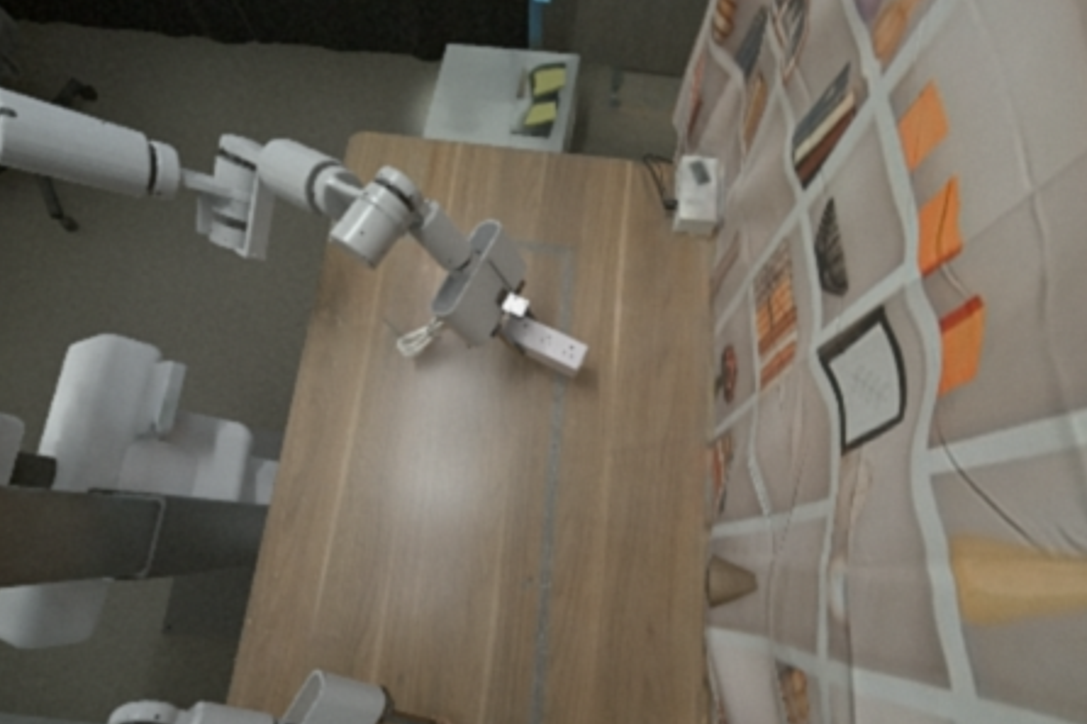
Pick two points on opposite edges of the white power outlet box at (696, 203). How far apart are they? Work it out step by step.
Real span ≈ 15.0 cm
Edges: (695, 233), (698, 156)
Span in pixels = √((698 − 695)² + (233 − 156)²) = 77 px
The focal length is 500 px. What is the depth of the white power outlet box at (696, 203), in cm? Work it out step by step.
Depth = focal length × real span ÷ span in pixels = 500 × 15.0 ÷ 77 = 97.4 cm
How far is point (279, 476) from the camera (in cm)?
84.4
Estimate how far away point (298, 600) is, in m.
0.802
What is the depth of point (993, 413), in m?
0.311
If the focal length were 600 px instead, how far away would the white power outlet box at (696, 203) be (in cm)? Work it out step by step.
Depth = focal length × real span ÷ span in pixels = 600 × 15.0 ÷ 77 = 116.9 cm
